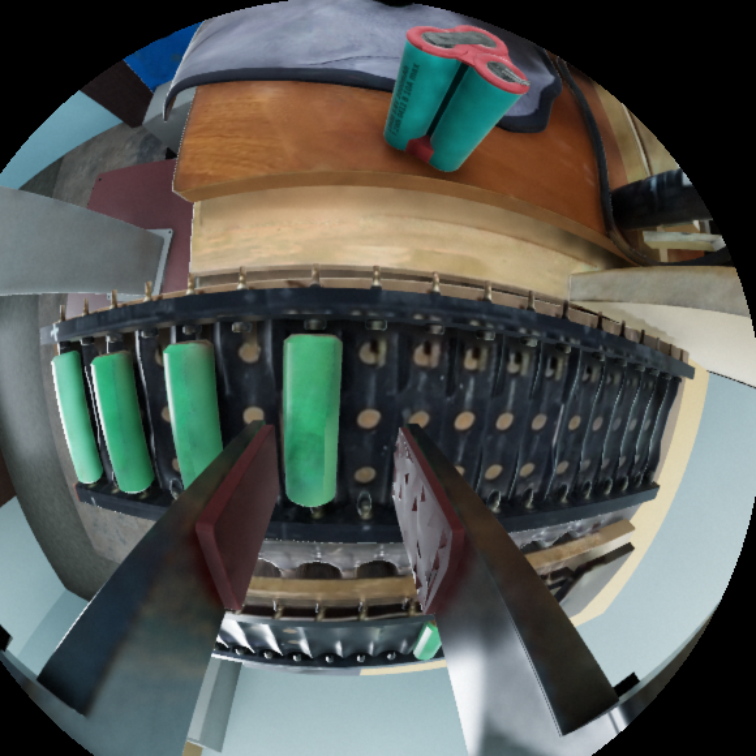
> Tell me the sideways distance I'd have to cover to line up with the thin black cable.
16.0 centimeters right
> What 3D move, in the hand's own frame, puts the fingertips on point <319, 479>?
0.6 centimeters left, 1.6 centimeters down, 1.7 centimeters forward
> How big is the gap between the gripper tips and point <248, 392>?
around 5.3 centimeters
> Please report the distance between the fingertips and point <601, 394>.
around 14.5 centimeters
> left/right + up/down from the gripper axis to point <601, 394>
14.0 centimeters right, 1.3 centimeters up
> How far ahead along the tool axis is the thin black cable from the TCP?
around 4.8 centimeters
